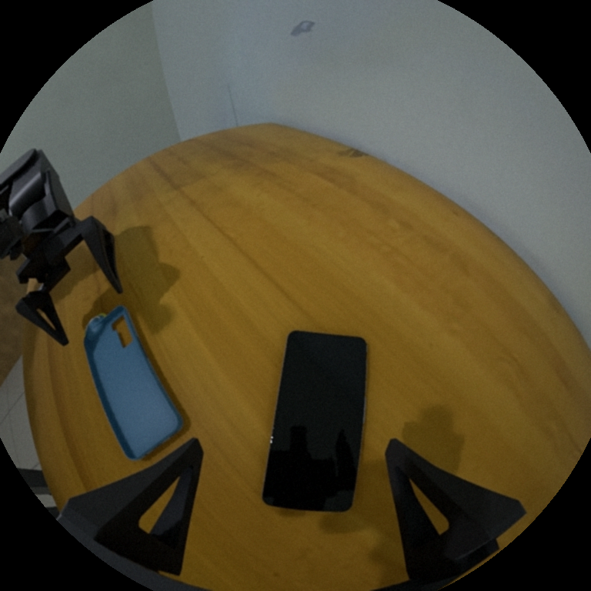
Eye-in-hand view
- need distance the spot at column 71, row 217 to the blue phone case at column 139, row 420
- ~21.7cm
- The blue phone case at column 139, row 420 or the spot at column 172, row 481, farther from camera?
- the blue phone case at column 139, row 420
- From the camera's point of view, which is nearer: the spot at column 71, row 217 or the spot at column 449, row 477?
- the spot at column 449, row 477
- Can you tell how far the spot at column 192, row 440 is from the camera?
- ~8.8cm
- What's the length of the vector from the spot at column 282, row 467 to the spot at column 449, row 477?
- ~13.4cm
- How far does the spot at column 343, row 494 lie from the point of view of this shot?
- ~12.8cm
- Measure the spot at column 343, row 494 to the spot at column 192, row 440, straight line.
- ~13.1cm
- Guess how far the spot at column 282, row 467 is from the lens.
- ~14.3cm
